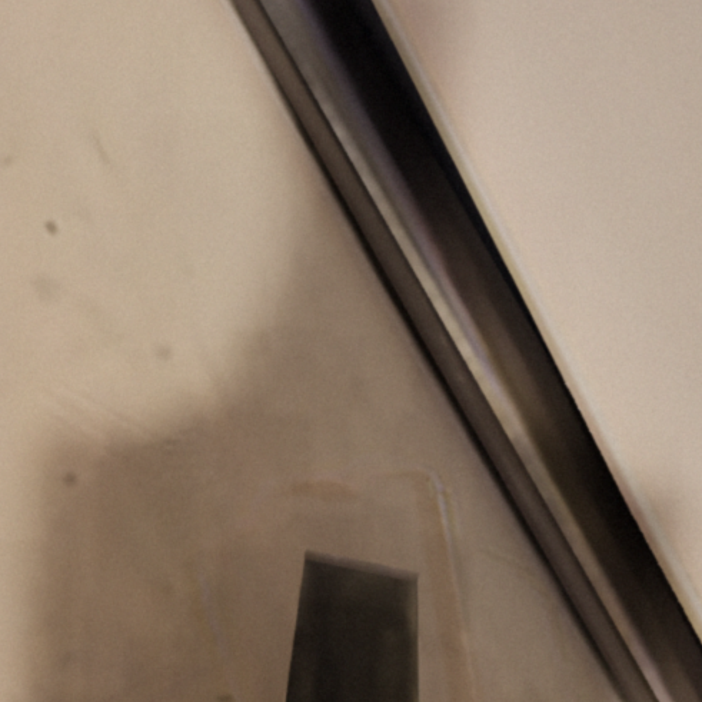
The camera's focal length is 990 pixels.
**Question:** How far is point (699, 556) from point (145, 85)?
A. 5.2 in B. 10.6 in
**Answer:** A.

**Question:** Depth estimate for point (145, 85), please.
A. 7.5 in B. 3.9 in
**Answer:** A.

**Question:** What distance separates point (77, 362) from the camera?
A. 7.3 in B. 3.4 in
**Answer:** A.

